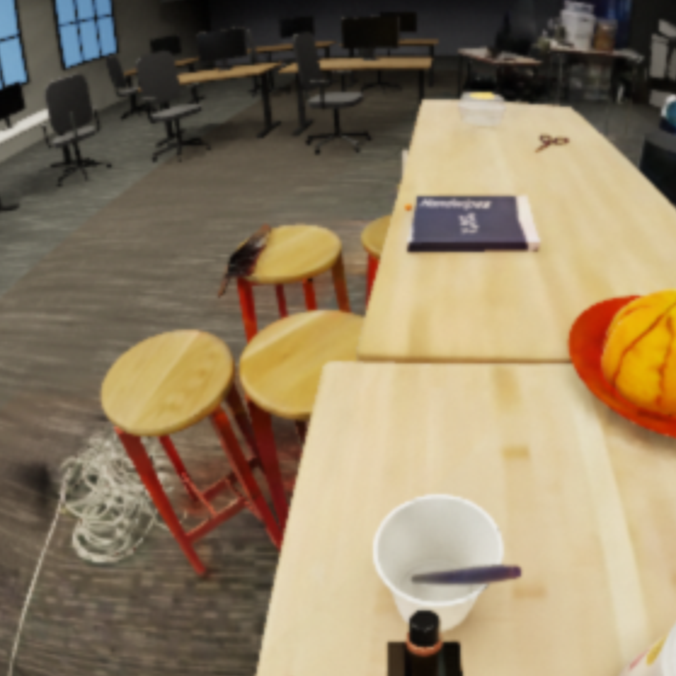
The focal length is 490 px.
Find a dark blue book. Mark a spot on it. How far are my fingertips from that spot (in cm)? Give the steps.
Where the fingertips would meet: pixel (422, 663), depth ≈ 12.1 cm
Dark blue book: pixel (512, 231), depth ≈ 78.8 cm
Forward = object depth − fingertip depth = 78.8 − 12.1 = 66.7 cm
Right of the fingertips ≈ 16.6 cm
Down from the fingertips ≈ -24.8 cm
Distance = √(forward² + right² + down²) = √(66.7² + 16.6² + (-24.8)²) = 73.1 cm
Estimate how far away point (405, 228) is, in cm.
82.8
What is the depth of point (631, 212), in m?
0.915
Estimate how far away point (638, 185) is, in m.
1.052
